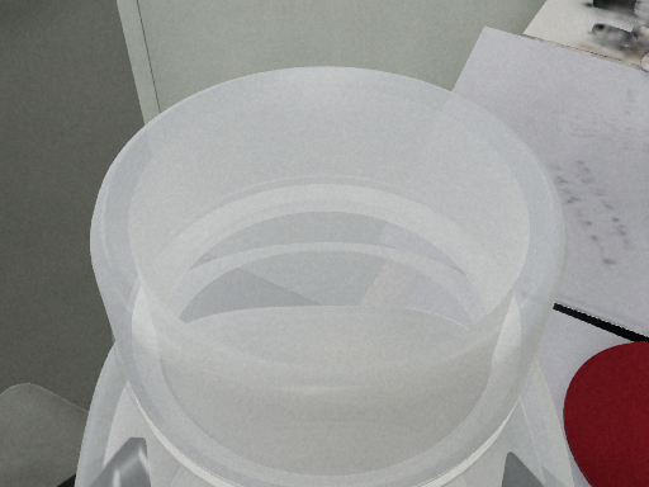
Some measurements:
Query: Which sits further from the lens, the spot at x=615, y=183 or the spot at x=12, y=438?
Result: the spot at x=12, y=438
Query: Tell me the distance between the camera and the spot at x=647, y=236.
Result: 33.3 centimeters
Query: Between the spot at x=600, y=157 and the spot at x=473, y=69, what's closest to the camera?
Result: the spot at x=600, y=157
